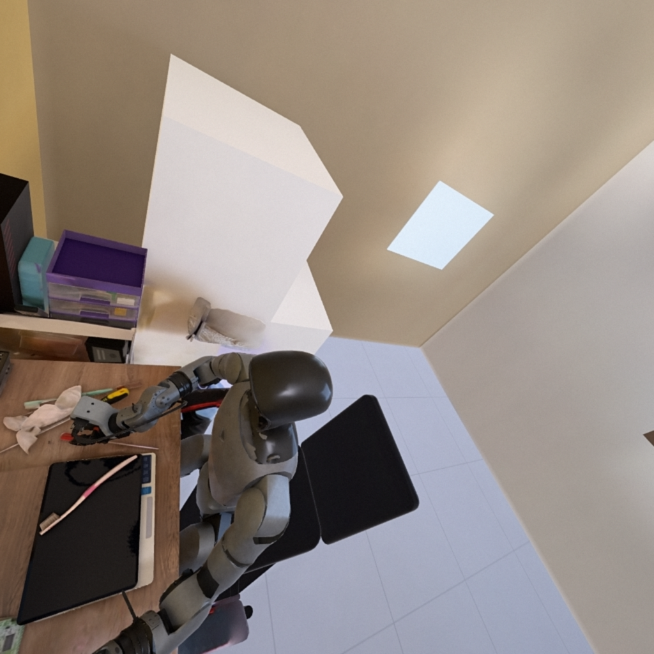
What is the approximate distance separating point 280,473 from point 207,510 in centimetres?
36.3

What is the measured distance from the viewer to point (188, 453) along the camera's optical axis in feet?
2.839

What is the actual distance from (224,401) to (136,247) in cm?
56.7

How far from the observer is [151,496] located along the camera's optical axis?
0.688 metres

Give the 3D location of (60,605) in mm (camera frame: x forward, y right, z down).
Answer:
(516, -459, 480)

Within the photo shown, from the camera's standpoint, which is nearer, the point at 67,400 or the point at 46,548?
the point at 46,548

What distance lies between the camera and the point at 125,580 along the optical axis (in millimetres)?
576

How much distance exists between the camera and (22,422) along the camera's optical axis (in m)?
0.660

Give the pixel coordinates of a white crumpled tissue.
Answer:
[25, 433]

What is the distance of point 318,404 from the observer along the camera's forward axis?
0.447 metres

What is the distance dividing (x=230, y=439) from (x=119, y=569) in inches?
13.67

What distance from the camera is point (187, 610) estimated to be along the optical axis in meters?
0.461

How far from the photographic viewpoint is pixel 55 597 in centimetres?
51.8

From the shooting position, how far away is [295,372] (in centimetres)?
43.2

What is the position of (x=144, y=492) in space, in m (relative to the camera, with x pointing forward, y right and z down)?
(0.685, -0.419, 0.380)

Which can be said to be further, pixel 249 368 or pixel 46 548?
pixel 46 548

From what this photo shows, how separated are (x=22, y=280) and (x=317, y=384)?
2.572 ft

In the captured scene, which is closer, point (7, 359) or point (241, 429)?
point (241, 429)
